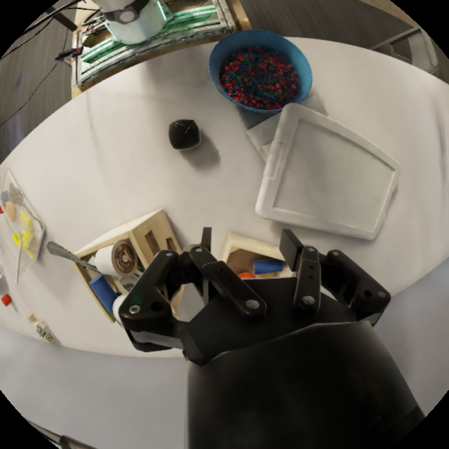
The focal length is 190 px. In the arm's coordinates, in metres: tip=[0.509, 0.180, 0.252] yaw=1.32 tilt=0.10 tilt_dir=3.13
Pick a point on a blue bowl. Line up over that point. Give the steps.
Blue bowl: at (244, 39)
Spot straight below the gripper: (233, 202)
Offset right in the image: about 0.007 m
Offset up in the image: about 0.316 m
Image right, in the arm's axes = (cos(yaw), sin(yaw)) = (cos(1.32), sin(1.32)) = (0.248, 0.969)
Image up, in the arm's axes = (-sin(yaw), cos(yaw)) = (-0.969, 0.248)
Move = offset right * image right + offset up * image up = 0.007 * (0.248, 0.969) + 0.316 * (-0.969, 0.248) = (-0.304, 0.085) m
Target = tip + move = (0.509, 0.180) + (-0.304, 0.085) = (0.205, 0.265) m
Length of the move = sqrt((-0.304)^2 + 0.085^2) = 0.316 m
Lined up before moving (within 0.02 m)? 0.316 >= 0.02, so no
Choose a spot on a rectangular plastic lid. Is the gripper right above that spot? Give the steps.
Rectangular plastic lid: at (308, 135)
Spot straight below the gripper: (233, 202)
Offset right in the image: about 0.112 m
Offset up in the image: about 0.127 m
Image right, in the arm's axes = (cos(yaw), sin(yaw)) = (cos(1.32), sin(1.32)) = (0.248, 0.969)
Image up, in the arm's axes = (-sin(yaw), cos(yaw)) = (-0.969, 0.248)
Move = offset right * image right + offset up * image up = 0.112 * (0.248, 0.969) + 0.127 * (-0.969, 0.248) = (-0.095, 0.140) m
Target = tip + move = (0.509, 0.180) + (-0.095, 0.140) = (0.414, 0.320) m
Length of the move = sqrt((-0.095)^2 + 0.140^2) = 0.169 m
Lined up (within 0.02 m)? 0.169 >= 0.02, so no
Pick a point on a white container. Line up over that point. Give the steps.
White container: at (122, 255)
Spot straight below the gripper: (233, 202)
Offset right in the image: about -0.148 m
Offset up in the image: about -0.043 m
Image right, in the arm's axes = (cos(yaw), sin(yaw)) = (cos(1.32), sin(1.32)) = (0.248, 0.969)
Image up, in the arm's axes = (-sin(yaw), cos(yaw)) = (-0.969, 0.248)
Move = offset right * image right + offset up * image up = -0.148 * (0.248, 0.969) + (-0.043) * (-0.969, 0.248) = (0.005, -0.154) m
Target = tip + move = (0.509, 0.180) + (0.005, -0.154) = (0.514, 0.026) m
Length of the move = sqrt(0.005^2 + (-0.154)^2) = 0.154 m
Lined up before moving (within 0.02 m)? 0.154 >= 0.02, so no
